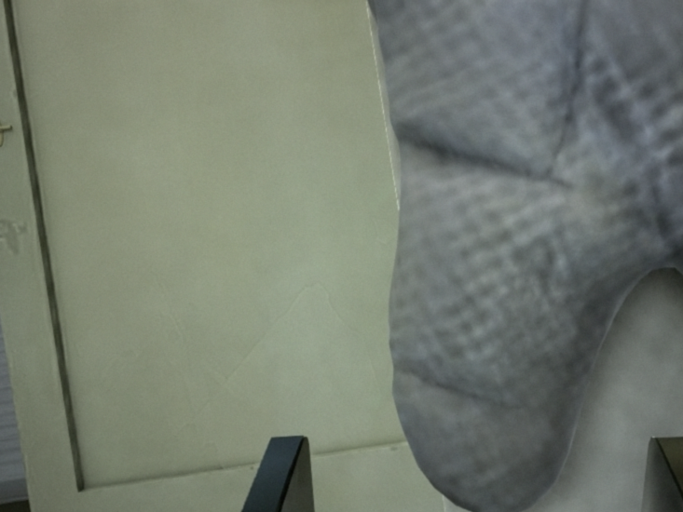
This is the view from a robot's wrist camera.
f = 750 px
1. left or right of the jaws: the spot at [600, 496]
right
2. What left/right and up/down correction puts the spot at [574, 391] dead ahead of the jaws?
21 mm right / 3 mm up
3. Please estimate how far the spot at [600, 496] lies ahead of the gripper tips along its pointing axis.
38 mm
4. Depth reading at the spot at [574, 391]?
159 mm
